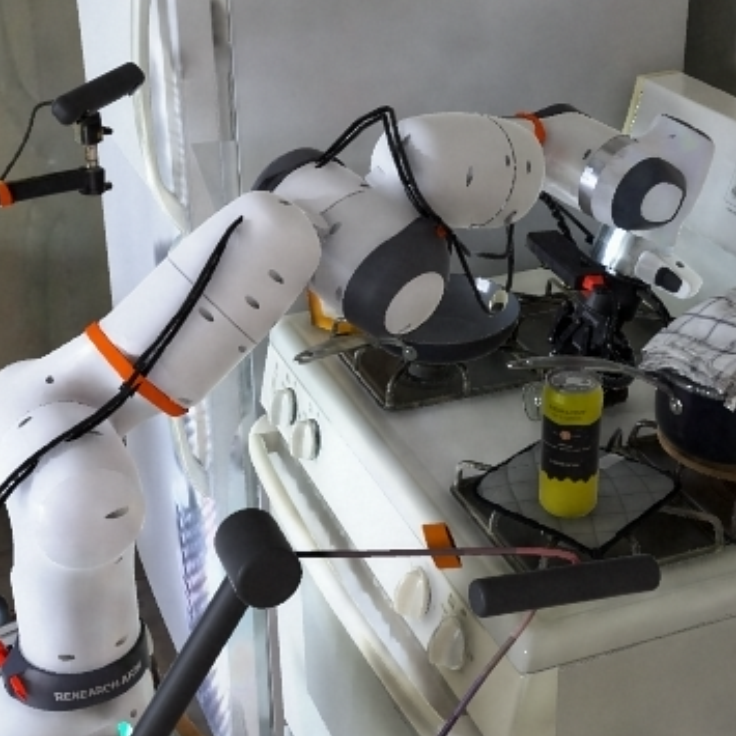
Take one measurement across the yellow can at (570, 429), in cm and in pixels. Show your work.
Actual span ≈ 15.2 cm
Edge pixels: (565, 517), (574, 367)
Apparent span = √((574 − 565)² + (517 − 367)²) = 150 px
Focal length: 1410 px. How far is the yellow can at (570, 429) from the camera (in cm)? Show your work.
Distance from the camera = focal length × actual span ÷ apparent span = 1410 × 15.2 ÷ 150 = 142.9 cm
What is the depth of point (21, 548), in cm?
119.1
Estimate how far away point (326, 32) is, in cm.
182.9
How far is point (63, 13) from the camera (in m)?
2.86
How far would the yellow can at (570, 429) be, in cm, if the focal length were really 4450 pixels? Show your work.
Distance from the camera = focal length × actual span ÷ apparent span = 4450 × 15.2 ÷ 150 = 450.9 cm
